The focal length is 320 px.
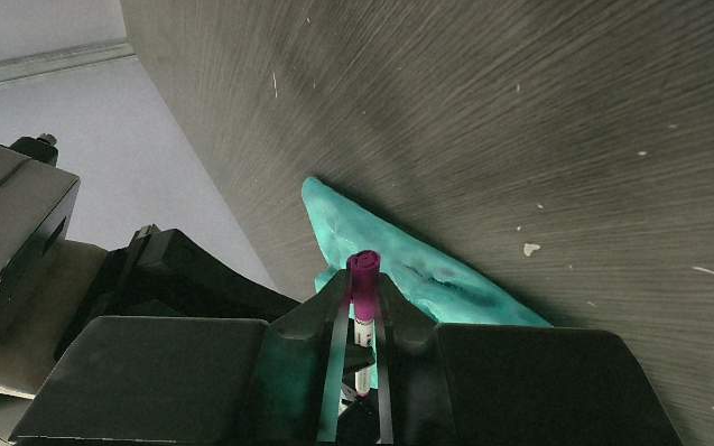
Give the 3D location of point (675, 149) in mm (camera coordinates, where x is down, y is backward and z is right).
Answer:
(-25, -110, 108)

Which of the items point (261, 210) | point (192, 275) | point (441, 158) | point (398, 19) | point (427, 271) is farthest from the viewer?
point (261, 210)

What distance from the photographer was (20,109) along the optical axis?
58.4 cm

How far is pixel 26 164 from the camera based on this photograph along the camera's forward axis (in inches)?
3.56

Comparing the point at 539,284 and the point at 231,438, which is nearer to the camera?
the point at 231,438

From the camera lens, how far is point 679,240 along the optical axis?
121 mm

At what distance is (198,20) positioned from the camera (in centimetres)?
33.8

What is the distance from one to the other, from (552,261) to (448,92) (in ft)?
0.330

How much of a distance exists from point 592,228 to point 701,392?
0.086 metres

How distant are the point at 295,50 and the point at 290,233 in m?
0.255

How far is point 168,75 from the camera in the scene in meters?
0.521

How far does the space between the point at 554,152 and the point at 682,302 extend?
78 mm

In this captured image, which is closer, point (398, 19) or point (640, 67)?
point (640, 67)

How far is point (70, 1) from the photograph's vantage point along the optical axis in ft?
1.724

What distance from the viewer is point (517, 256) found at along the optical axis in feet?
0.590

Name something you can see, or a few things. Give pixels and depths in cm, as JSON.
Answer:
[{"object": "purple pen cap", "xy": [370, 263], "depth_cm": 13.1}]

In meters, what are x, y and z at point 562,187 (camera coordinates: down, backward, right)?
(-0.016, -0.144, 0.091)

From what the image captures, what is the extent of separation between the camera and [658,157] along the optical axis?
0.114m
